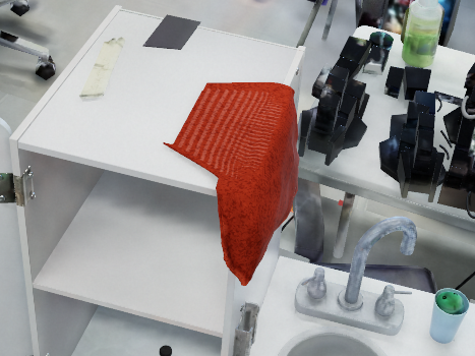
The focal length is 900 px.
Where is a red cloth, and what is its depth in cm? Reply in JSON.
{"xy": [237, 120], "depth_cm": 100.6}
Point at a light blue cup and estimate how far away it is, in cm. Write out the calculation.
Location: (443, 325)
Edge pixels: (433, 338), (457, 291)
Size in pixels = sqrt((457 - 433)^2 + (338 - 291)^2) = 53 px
Physical size: about 7.6 cm
Distance = focal length * physical size / size in pixels = 900 * 7.6 / 53 = 129.1 cm
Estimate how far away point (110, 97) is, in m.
1.025
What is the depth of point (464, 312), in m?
1.255
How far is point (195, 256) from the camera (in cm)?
114.3
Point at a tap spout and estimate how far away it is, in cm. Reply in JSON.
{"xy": [364, 240], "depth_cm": 121.6}
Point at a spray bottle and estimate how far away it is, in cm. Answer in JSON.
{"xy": [413, 39], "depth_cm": 224.4}
